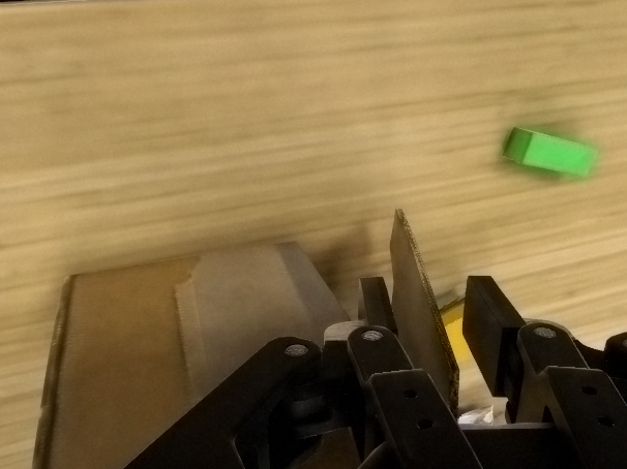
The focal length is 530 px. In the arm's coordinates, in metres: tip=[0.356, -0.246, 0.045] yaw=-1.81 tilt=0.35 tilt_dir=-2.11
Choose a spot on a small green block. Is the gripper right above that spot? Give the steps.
Small green block: at (543, 151)
Spot straight below the gripper: (315, 197)
Gap right in the picture ~ 0.120 m
Gap up in the picture ~ 0.015 m
Picture right, in the arm's axes = (cos(yaw), sin(yaw)) = (cos(-1.81), sin(-1.81)) = (-0.237, -0.972)
Picture up, in the arm's axes = (-sin(yaw), cos(yaw)) = (0.972, -0.237)
Move = gap right * picture right + gap up * picture up = 0.120 * (-0.237, -0.972) + 0.015 * (0.972, -0.237) = (-0.014, -0.120) m
Goal = tip + move = (0.356, -0.246) + (-0.014, -0.120) = (0.342, -0.366) m
Distance to move = sqrt((-0.014)**2 + (-0.120)**2) = 0.121 m
Lined up (within 0.02 m)? 0.121 >= 0.02, so no
